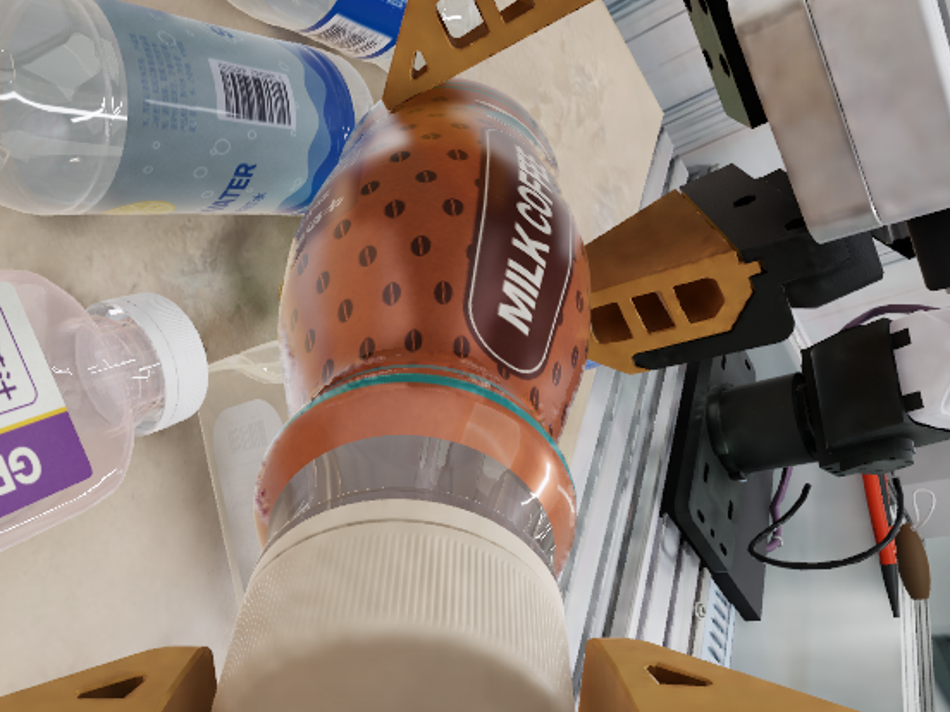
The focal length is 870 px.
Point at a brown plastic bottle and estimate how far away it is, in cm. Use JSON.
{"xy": [384, 398], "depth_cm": 10.0}
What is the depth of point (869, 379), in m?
0.513
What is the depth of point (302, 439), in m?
0.102
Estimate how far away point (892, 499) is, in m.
1.065
